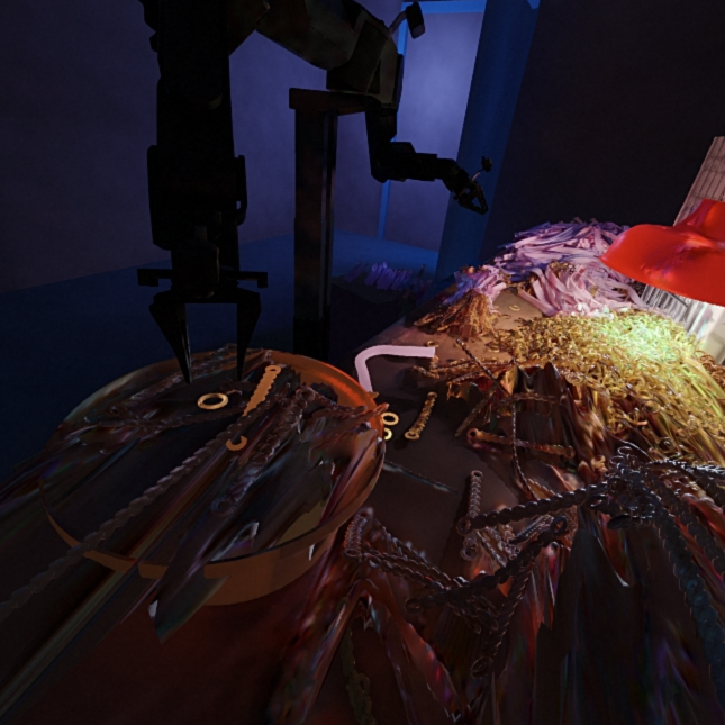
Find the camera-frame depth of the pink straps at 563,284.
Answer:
Approx. 115.1 cm
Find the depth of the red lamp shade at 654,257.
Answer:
Approx. 70.0 cm
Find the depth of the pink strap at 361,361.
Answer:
Approx. 75.1 cm
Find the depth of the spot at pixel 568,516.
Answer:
Approx. 35.1 cm
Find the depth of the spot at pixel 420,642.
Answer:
Approx. 32.7 cm
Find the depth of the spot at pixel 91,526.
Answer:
Approx. 29.9 cm
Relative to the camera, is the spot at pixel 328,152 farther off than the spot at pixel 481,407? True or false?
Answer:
True
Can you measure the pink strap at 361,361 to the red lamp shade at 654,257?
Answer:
Approx. 56.1 cm
